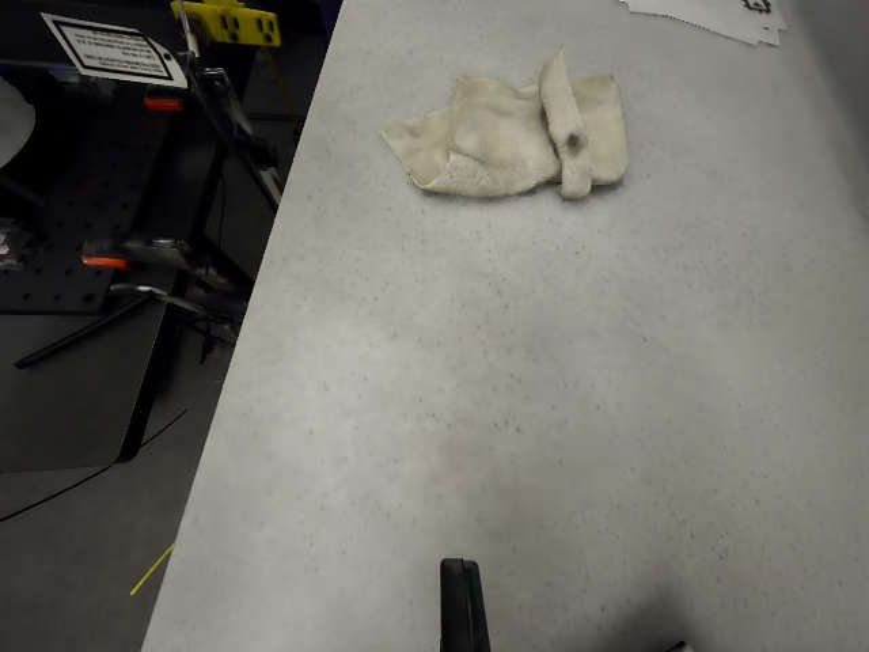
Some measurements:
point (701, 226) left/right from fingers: 25.5 cm right.
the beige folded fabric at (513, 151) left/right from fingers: 6.9 cm right.
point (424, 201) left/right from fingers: 1.7 cm left.
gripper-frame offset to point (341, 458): 7.2 cm left, 3.3 cm down, 11.3 cm forward.
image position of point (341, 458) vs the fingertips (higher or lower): Higher.
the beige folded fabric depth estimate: 30.2 cm.
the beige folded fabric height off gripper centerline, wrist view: 20.6 cm up.
